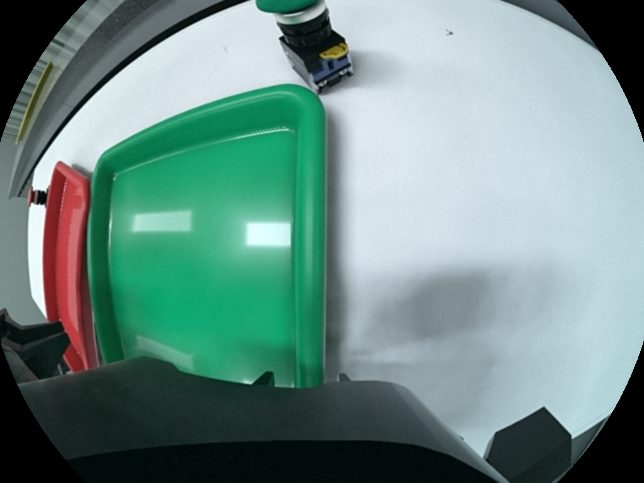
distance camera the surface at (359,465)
~0.011 meters.
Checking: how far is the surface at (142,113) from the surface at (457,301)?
~0.332 meters.
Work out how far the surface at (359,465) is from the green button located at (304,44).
~0.149 meters.
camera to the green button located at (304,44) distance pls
~0.095 meters.
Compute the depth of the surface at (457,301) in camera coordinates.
~0.119 meters.
